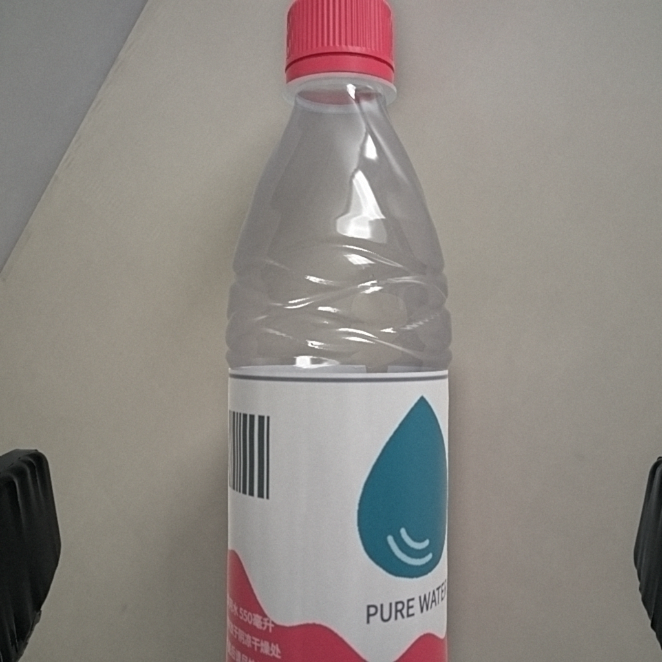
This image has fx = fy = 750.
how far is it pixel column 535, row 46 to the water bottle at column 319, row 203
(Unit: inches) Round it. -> 3
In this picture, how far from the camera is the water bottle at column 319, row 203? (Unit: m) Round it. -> 0.19
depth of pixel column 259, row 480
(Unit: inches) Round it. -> 7
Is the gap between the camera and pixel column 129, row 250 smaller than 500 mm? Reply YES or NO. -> YES.
